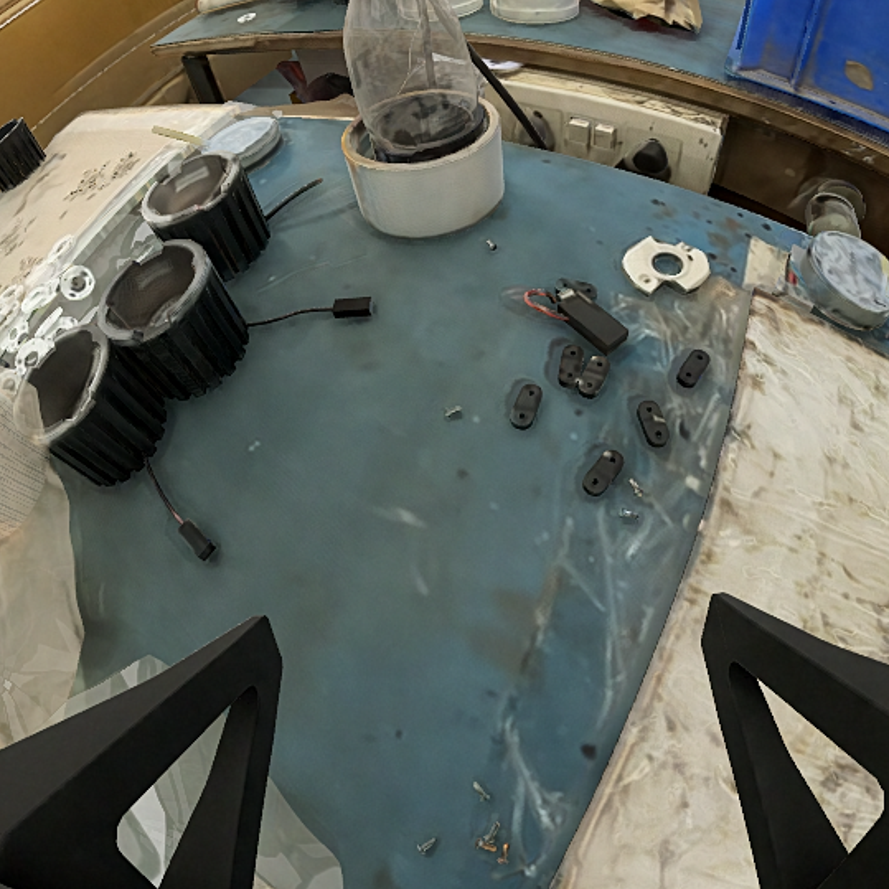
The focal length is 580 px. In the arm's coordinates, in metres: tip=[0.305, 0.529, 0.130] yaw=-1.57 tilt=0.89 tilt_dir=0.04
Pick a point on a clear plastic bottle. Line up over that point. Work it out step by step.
Clear plastic bottle: pixel (401, 5)
Where the gripper would land: (507, 673)
Gap right in the picture: about -0.024 m
Gap up in the picture: about 0.239 m
Picture right, in the arm's axes = (cos(yaw), sin(yaw)) = (cos(-1.57), sin(-1.57)) = (0.001, -1.000)
Picture up, in the arm's axes = (-sin(yaw), cos(yaw)) = (1.000, 0.001)
Move = gap right * picture right + gap up * picture up = -0.024 * (0.001, -1.000) + 0.239 * (1.000, 0.001) = (0.239, 0.024) m
Goal = tip + move = (0.305, 0.529) + (0.239, 0.024) = (0.544, 0.553) m
Distance to move = sqrt(0.239^2 + 0.024^2) = 0.240 m
Lined up before moving (within 0.02 m)? 0.240 >= 0.02, so no
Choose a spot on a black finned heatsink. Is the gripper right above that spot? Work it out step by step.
Black finned heatsink: pixel (160, 297)
Where the gripper would land: (507, 673)
Gap right in the picture: about -0.165 m
Gap up in the picture: about 0.180 m
Picture right, in the arm's axes = (cos(yaw), sin(yaw)) = (cos(-1.57), sin(-1.57)) = (0.001, -1.000)
Picture up, in the arm's axes = (-sin(yaw), cos(yaw)) = (1.000, 0.001)
Move = gap right * picture right + gap up * picture up = -0.165 * (0.001, -1.000) + 0.180 * (1.000, 0.001) = (0.180, 0.165) m
Goal = tip + move = (0.305, 0.529) + (0.180, 0.165) = (0.485, 0.694) m
Distance to move = sqrt(0.180^2 + 0.165^2) = 0.244 m
Lined up (within 0.02 m)? 0.244 >= 0.02, so no
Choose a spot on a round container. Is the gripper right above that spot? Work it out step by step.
Round container: pixel (249, 139)
Where the gripper would land: (507, 673)
Gap right in the picture: about -0.158 m
Gap up in the picture: about 0.345 m
Picture right, in the arm's axes = (cos(yaw), sin(yaw)) = (cos(-1.57), sin(-1.57)) = (0.001, -1.000)
Picture up, in the arm's axes = (-sin(yaw), cos(yaw)) = (1.000, 0.001)
Move = gap right * picture right + gap up * picture up = -0.158 * (0.001, -1.000) + 0.345 * (1.000, 0.001) = (0.345, 0.158) m
Goal = tip + move = (0.305, 0.529) + (0.345, 0.158) = (0.650, 0.687) m
Distance to move = sqrt(0.345^2 + 0.158^2) = 0.379 m
Lined up (within 0.02 m)? 0.379 >= 0.02, so no
